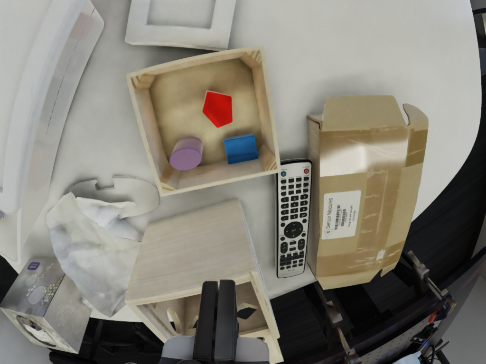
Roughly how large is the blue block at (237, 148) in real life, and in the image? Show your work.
Physical size ≈ 3.7 cm
Endpoints: (225, 151), (256, 145)
Size in pixels = √((256 − 225)² + (151 − 145)²) = 32 px
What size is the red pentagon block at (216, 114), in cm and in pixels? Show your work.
Physical size ≈ 3.6 cm
Endpoints: (216, 91), (217, 127)
Size in pixels = √((217 − 216)² + (127 − 91)²) = 36 px
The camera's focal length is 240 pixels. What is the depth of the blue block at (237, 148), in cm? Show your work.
Depth = focal length × physical size / size in pixels = 240 × 3.7 / 32 = 27.8 cm
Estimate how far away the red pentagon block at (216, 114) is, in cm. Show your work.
Depth = focal length × physical size / size in pixels = 240 × 3.6 / 36 = 24.0 cm
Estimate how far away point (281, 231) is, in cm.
34.0
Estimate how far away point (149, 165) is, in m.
0.296
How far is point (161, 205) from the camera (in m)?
0.321
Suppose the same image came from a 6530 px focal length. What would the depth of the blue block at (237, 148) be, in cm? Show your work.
Depth = focal length × physical size / size in pixels = 6530 × 3.7 / 32 = 755.0 cm
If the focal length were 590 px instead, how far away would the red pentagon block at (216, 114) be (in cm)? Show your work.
Depth = focal length × physical size / size in pixels = 590 × 3.6 / 36 = 59.0 cm
